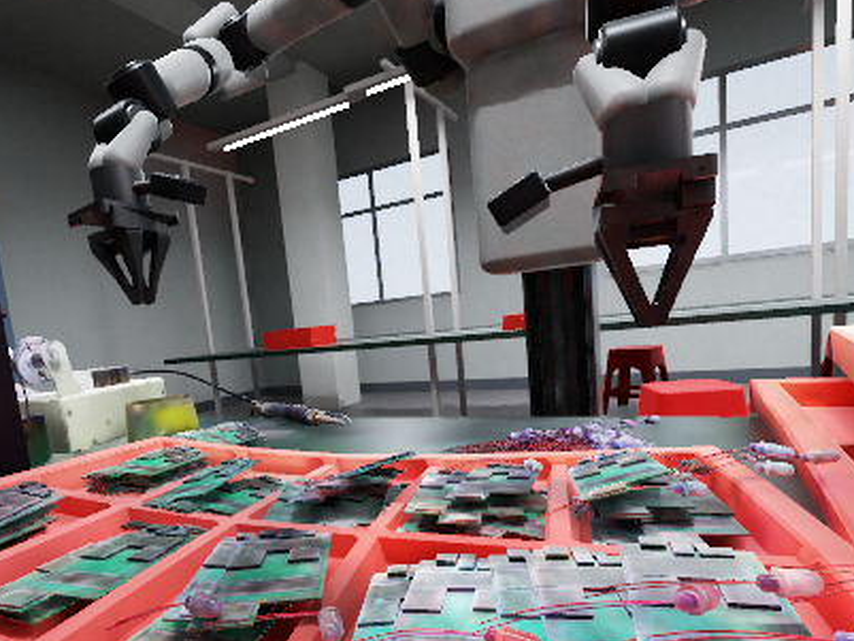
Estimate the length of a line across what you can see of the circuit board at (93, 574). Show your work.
Physical span: about 7.5 cm
Edges: (18, 613), (183, 530)
Span in pixels = sqrt((183 - 18)^2 + (613 - 530)^2) = 185 px
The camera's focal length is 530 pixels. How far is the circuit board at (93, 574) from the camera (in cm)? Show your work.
Distance = focal length * physical span / span in pixels = 530 * 7.5 / 185 = 21.5 cm
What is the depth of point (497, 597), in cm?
16.6
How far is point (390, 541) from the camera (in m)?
0.23
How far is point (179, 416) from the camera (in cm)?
60.3
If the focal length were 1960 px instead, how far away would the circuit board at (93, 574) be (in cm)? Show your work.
Distance = focal length * physical span / span in pixels = 1960 * 7.5 / 185 = 79.5 cm
